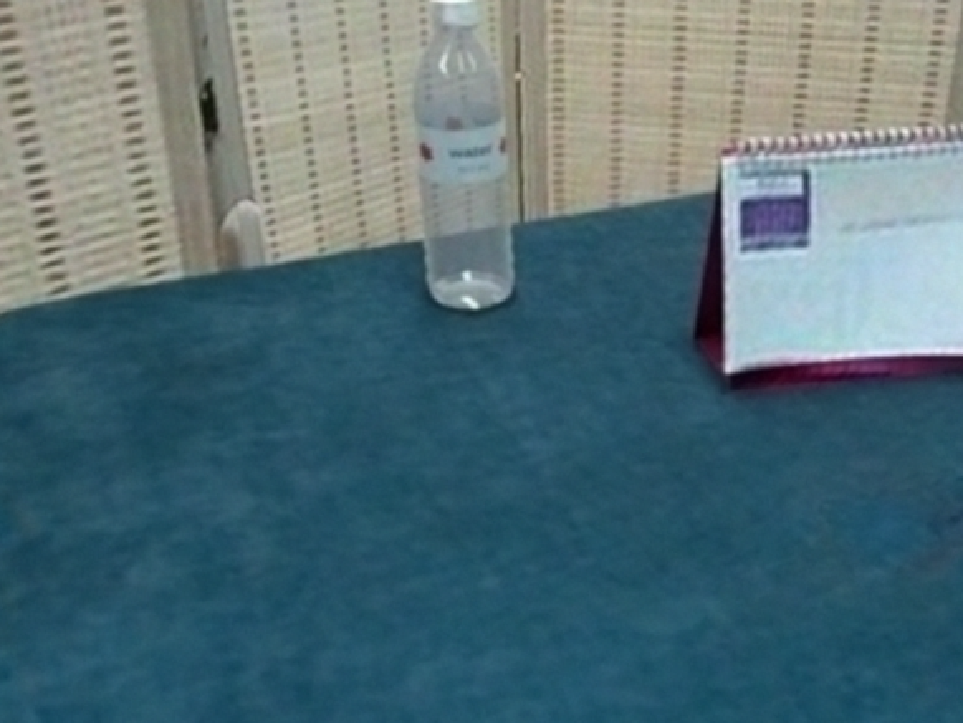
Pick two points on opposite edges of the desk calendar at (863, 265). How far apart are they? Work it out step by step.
True size ≈ 16.8 cm
Edges: (855, 132), (871, 377)
Apparent size = √((871 − 855)² + (377 − 132)²) = 246 px
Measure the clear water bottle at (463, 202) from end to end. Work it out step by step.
True size ≈ 19.6 cm
Edges: (454, 33), (469, 307)
Apparent size = √((469 − 454)² + (307 − 33)²) = 274 px
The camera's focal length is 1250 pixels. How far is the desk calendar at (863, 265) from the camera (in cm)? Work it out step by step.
Distance from the camera = focal length × true size ÷ apparent size = 1250 × 16.8 ÷ 246 = 85.4 cm
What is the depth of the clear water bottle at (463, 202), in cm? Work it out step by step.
Distance from the camera = focal length × true size ÷ apparent size = 1250 × 19.6 ÷ 274 = 89.4 cm
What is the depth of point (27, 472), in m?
0.738
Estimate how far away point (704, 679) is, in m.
0.607
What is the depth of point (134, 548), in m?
0.681
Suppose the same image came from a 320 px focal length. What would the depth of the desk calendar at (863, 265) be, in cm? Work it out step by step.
Distance from the camera = focal length × true size ÷ apparent size = 320 × 16.8 ÷ 246 = 21.9 cm
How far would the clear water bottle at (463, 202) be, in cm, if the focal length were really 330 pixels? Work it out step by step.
Distance from the camera = focal length × true size ÷ apparent size = 330 × 19.6 ÷ 274 = 23.6 cm
